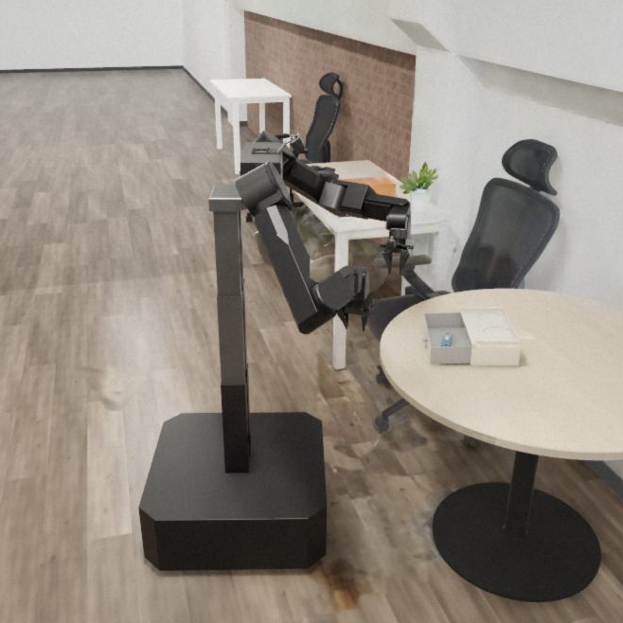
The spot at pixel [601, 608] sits 7.5 feet from the camera.
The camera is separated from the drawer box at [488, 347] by 7.0 feet.
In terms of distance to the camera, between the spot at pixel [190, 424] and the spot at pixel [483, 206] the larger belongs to the spot at pixel [483, 206].
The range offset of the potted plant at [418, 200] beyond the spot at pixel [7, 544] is 3.0 feet.
